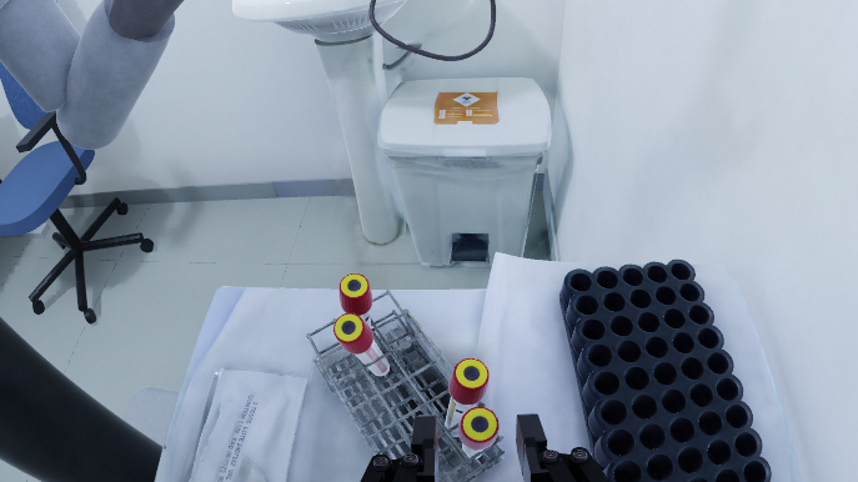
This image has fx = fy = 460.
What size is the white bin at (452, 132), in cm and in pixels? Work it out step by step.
Actual size ≈ 49.6 cm
Edge pixels: (463, 78), (463, 260)
Apparent size = 260 − 78 = 182 px
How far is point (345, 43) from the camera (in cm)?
95.0
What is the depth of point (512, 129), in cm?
97.8
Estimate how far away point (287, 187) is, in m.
1.549
